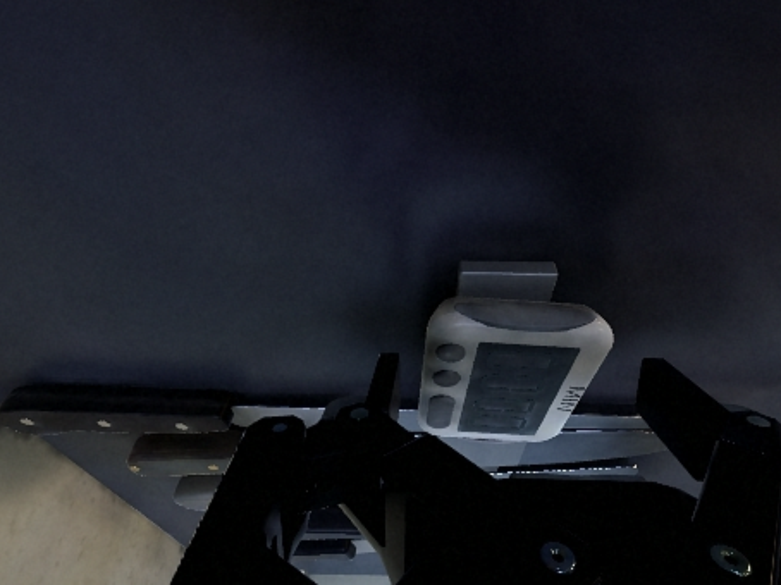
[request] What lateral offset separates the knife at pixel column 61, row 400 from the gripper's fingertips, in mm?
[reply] left: 208
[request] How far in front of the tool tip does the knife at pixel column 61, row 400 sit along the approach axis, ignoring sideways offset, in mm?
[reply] 25
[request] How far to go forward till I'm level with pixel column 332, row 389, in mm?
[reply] 37
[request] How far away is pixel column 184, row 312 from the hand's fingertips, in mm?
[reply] 133
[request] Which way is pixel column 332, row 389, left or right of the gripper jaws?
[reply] left
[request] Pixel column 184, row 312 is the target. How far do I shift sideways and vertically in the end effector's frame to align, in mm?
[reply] left: 132, then up: 17
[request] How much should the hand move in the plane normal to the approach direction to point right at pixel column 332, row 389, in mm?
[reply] left: 80, then down: 33
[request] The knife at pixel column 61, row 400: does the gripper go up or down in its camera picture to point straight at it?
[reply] down
